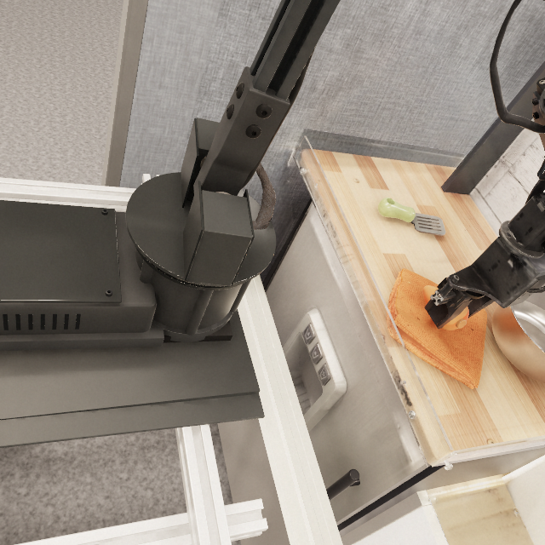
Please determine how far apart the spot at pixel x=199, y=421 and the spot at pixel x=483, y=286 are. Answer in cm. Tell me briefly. ~25.7 centimeters
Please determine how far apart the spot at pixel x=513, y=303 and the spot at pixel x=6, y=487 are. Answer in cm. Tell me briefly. ~81.4 centimeters
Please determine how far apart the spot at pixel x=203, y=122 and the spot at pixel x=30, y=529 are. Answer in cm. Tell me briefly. ~75.3 centimeters
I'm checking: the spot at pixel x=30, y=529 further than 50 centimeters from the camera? Yes
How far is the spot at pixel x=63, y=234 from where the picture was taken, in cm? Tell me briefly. About 34.5 centimeters.
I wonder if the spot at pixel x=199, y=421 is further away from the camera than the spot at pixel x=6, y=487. No
